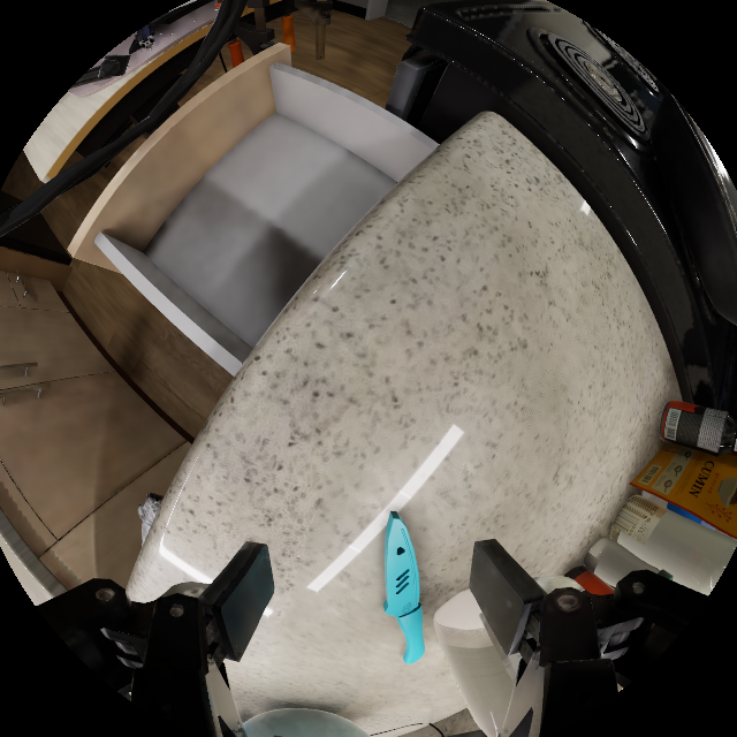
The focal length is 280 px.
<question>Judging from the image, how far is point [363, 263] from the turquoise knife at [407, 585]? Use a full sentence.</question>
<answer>The turquoise knife at [407, 585] lies at a distance from point [363, 263] of about 0.208 metres.</answer>
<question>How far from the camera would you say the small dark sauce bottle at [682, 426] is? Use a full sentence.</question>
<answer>Measured from the camera, the small dark sauce bottle at [682, 426] is 0.165 metres away.</answer>
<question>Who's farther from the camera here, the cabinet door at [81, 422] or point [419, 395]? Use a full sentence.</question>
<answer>In terms of distance to the camera, between the cabinet door at [81, 422] and point [419, 395] the larger belongs to the cabinet door at [81, 422].</answer>
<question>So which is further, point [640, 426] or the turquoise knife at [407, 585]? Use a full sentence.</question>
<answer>Of point [640, 426] and the turquoise knife at [407, 585], the camera is farther from point [640, 426].</answer>
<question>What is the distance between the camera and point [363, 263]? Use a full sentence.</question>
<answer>Point [363, 263] sits 0.142 metres from the camera.</answer>
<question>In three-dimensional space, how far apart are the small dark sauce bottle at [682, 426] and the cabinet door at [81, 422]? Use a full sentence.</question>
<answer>The cabinet door at [81, 422] lies at a distance from the small dark sauce bottle at [682, 426] of about 1.160 metres.</answer>
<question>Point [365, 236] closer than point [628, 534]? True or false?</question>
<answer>True.</answer>
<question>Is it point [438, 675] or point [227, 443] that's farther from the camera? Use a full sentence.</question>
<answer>Between point [227, 443] and point [438, 675], the one that lies farther from the camera is point [438, 675].</answer>
